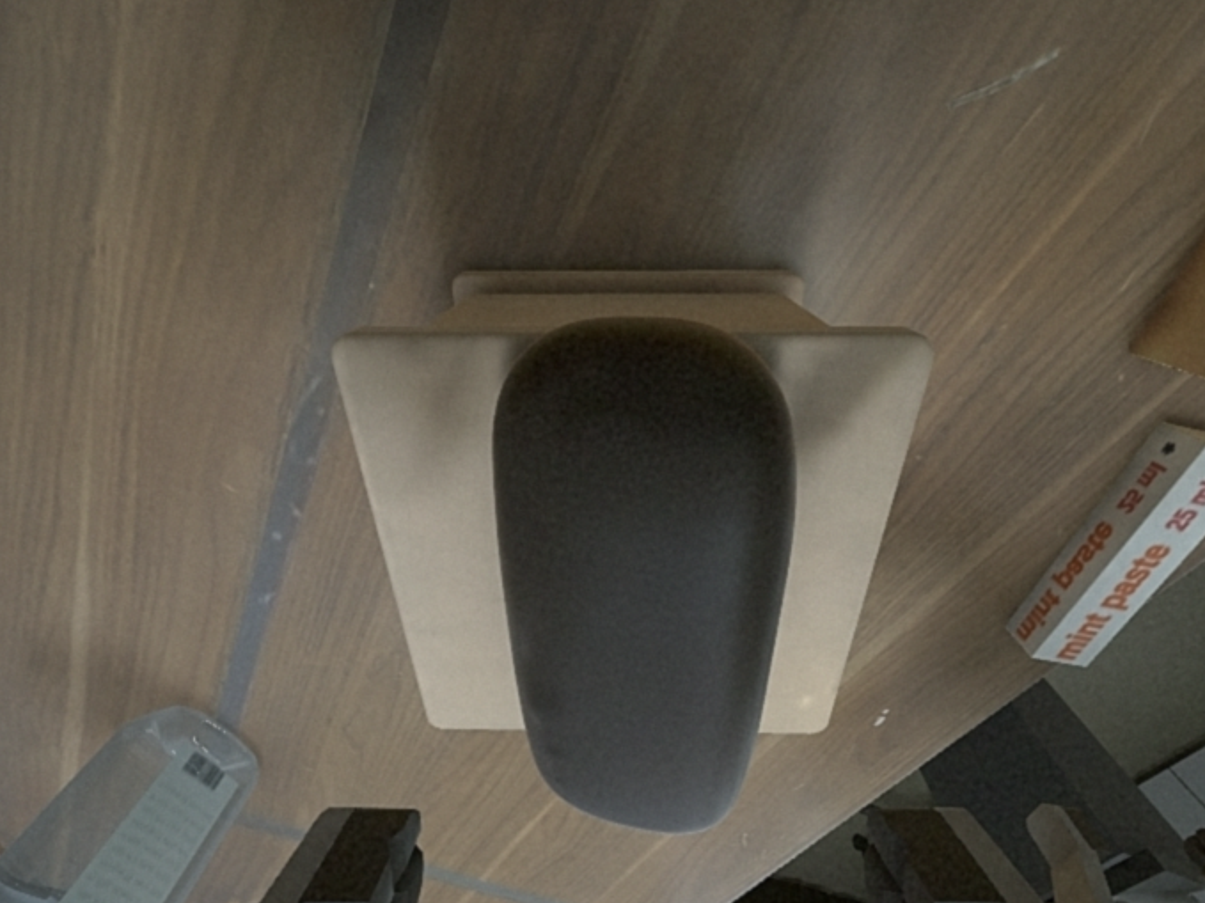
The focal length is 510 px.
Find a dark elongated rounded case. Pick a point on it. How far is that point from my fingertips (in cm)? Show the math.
Where the fingertips would meet: pixel (643, 833), depth ≈ 8.7 cm
Dark elongated rounded case: pixel (689, 581), depth ≈ 10.5 cm
Ahead = object depth − fingertip depth = 10.5 − 8.7 = 1.8 cm
Right of the fingertips ≈ 1.0 cm
Down from the fingertips ≈ -3.9 cm
Distance = √(ahead² + right² + down²) = √(1.8² + 1.0² + (-3.9)²) = 4.4 cm
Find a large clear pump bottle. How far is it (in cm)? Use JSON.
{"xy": [174, 783], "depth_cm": 32.3}
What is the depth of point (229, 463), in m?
0.269
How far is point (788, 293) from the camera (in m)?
0.215
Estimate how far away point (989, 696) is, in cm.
34.2
